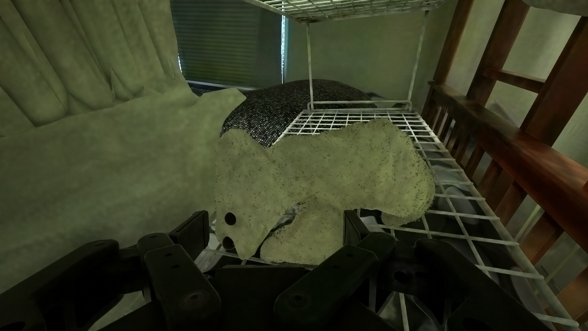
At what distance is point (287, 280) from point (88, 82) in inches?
5.31

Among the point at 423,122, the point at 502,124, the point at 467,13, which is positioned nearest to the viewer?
the point at 423,122

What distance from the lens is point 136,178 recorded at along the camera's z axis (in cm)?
12.4

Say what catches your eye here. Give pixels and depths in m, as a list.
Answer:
- white wire shelf rack (568,322): 0.117 m
- plush toy (262,179): 0.140 m

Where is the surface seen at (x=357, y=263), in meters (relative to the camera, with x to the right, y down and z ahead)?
(0.020, 0.031, 0.071)

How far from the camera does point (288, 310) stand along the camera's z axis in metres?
0.052

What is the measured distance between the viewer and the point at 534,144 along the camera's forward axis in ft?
1.426

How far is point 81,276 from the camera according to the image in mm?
91

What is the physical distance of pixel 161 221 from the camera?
0.143 meters

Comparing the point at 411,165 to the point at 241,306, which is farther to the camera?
the point at 411,165

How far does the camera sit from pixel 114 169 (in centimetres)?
11.5

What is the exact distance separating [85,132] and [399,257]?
0.154 metres

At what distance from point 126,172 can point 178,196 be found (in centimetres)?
3.7

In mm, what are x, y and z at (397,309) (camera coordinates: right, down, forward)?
(126, 176, 276)

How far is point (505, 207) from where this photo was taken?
1.521 ft

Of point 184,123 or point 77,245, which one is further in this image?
point 184,123

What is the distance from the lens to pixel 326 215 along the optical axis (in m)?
0.162

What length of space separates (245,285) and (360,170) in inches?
4.39
